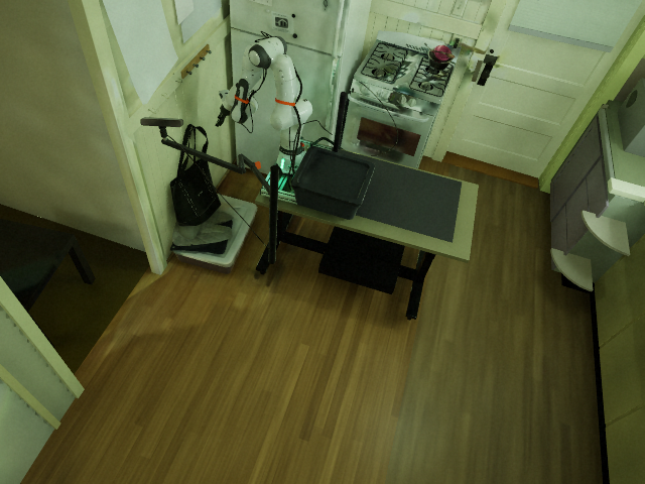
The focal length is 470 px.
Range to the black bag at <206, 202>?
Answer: ~3.11 m
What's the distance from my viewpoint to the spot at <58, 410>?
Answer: ~2.42 m
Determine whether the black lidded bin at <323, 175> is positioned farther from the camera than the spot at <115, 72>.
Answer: yep
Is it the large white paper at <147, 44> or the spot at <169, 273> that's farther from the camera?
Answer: the spot at <169, 273>
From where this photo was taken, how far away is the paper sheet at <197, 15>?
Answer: ~2.53 m
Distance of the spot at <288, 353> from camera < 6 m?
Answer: yep
